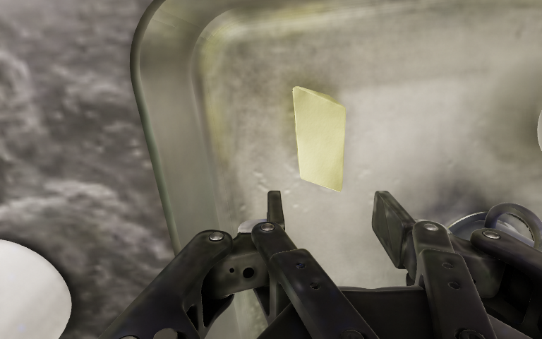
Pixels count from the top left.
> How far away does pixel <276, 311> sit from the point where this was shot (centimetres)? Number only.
10.0
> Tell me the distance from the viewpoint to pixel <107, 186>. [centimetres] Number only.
16.5
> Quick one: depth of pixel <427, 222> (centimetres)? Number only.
12.6
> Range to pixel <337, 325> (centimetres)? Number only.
7.2
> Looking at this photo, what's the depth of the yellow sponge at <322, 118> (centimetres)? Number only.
25.6
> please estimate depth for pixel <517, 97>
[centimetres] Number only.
29.4
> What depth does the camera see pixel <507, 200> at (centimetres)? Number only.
33.1
